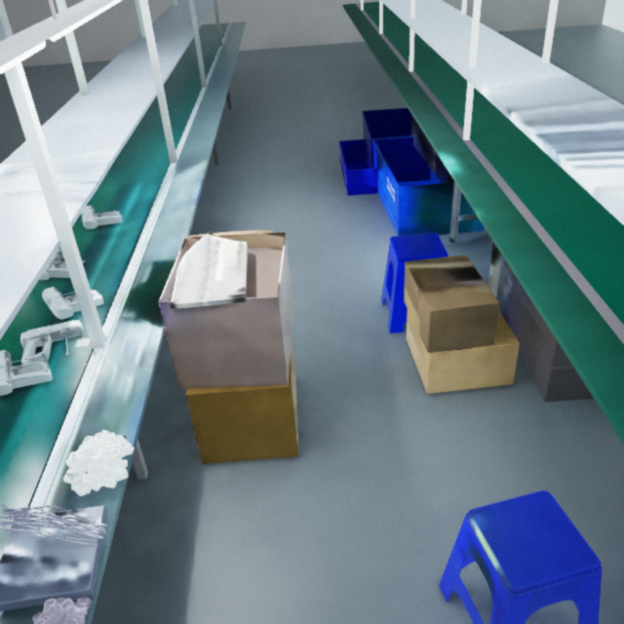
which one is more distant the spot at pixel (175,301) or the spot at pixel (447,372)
The spot at pixel (447,372) is more distant.

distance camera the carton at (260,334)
Roughly 2.42 meters.

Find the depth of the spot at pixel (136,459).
Somewhere near 2.67 meters.

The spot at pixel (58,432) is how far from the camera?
It's roughly 1.96 meters from the lens.

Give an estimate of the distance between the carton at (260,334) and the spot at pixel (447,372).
Around 1.08 meters.

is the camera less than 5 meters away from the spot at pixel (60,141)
Yes.

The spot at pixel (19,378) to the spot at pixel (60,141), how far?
Close to 1.37 meters.

